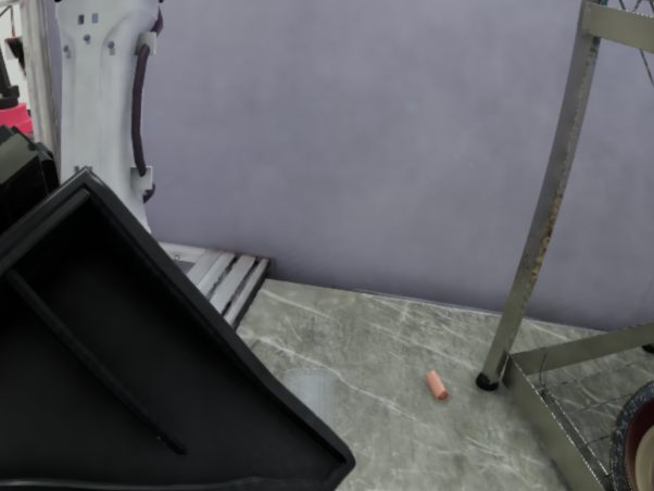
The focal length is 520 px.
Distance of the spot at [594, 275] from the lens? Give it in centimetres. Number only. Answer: 62.2
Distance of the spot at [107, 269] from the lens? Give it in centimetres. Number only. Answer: 10.1
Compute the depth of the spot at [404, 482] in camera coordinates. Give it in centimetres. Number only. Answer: 39.5
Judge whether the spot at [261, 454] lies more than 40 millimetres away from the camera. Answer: Yes.
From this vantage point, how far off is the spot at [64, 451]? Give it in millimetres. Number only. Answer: 85
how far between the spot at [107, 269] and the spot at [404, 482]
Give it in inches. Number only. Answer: 14.4
